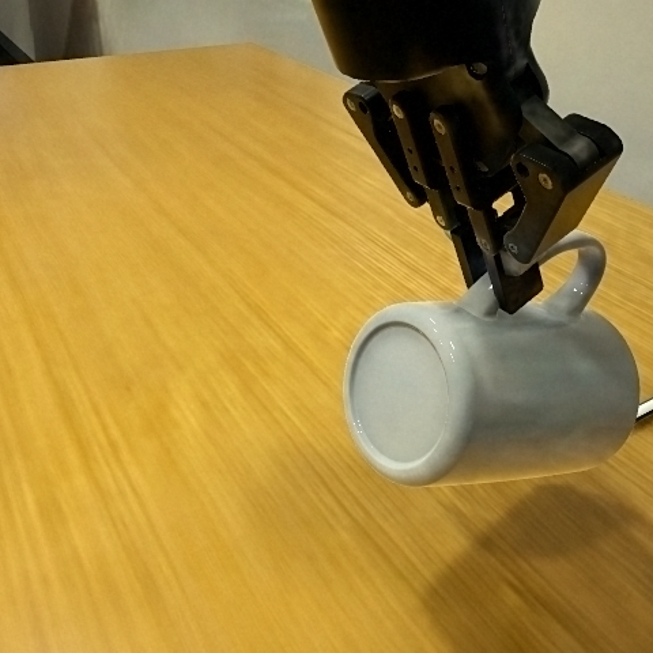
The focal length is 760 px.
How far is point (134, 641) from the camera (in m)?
0.360
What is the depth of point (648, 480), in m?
0.457
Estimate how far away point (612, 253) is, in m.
0.730
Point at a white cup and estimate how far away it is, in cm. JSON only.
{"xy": [506, 391], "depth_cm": 31.5}
